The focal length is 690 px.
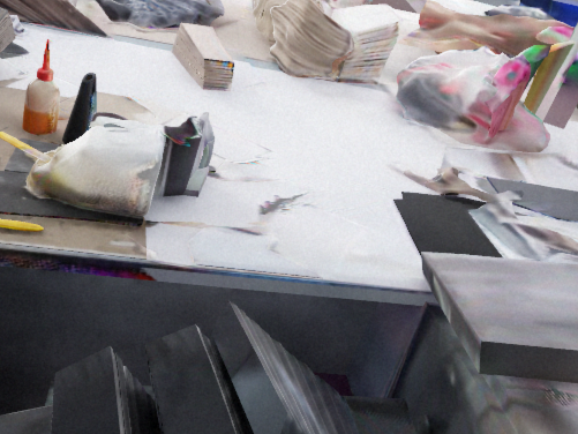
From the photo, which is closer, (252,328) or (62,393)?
(62,393)

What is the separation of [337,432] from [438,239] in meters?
0.491

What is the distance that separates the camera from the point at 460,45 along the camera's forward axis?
2.296m

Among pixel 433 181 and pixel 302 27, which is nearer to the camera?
pixel 433 181

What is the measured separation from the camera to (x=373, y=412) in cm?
105.4

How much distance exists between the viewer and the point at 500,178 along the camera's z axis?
1.629 metres

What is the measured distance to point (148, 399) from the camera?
899 millimetres

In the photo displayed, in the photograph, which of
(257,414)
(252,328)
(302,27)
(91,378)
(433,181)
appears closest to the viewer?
(257,414)

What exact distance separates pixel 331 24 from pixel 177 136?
85.0cm

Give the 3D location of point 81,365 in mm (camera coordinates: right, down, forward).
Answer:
(-248, 177, 815)

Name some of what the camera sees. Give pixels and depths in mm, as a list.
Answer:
- crumpled dark grey bag (185, 2): 1923 mm
- clear bag (432, 83): 1747 mm
- white plastic glue jug (133, 155): 1005 mm

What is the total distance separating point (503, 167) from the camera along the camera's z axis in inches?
66.15

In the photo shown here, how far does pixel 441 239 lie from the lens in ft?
4.284

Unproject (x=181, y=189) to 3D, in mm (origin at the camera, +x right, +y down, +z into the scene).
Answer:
(-182, -46, 1166)

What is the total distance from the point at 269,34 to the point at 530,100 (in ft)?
2.401

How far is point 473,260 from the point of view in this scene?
117.4 cm

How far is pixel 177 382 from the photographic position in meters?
0.760

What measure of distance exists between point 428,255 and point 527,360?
0.224 meters
